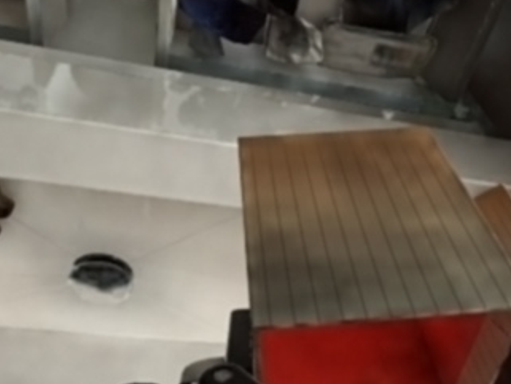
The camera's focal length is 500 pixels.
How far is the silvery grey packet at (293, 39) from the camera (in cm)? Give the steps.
True size ≈ 5.6 cm
Edge pixels: (264, 39), (321, 39)
Apparent size = 321 − 264 = 57 px
Distance from the camera = focal length × true size / apparent size = 500 × 5.6 / 57 = 49.1 cm
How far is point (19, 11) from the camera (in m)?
0.46
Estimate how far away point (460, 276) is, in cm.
12.9
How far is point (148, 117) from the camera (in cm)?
30.7
